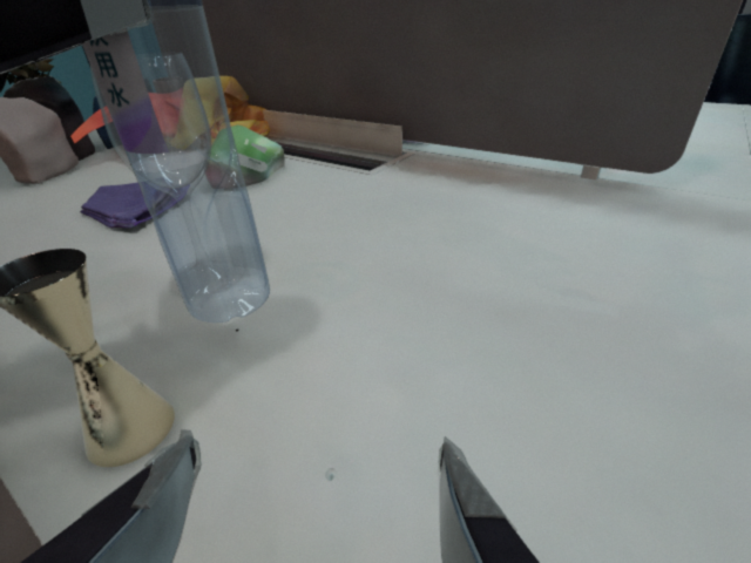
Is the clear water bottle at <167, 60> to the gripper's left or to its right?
left
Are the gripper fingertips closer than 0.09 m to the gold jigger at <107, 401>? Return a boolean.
false
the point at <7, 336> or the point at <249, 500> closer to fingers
point at <249, 500>
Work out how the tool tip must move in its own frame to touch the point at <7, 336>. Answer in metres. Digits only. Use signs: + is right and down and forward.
-0.305, 0.094, 0.228
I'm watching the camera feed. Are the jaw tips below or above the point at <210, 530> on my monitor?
above
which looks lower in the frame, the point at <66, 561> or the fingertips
the point at <66, 561>
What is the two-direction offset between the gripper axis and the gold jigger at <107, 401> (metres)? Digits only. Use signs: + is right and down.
-0.138, 0.068
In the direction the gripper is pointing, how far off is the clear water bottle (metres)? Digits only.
0.145
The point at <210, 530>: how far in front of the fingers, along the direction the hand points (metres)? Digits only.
0.068
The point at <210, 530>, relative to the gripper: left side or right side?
left
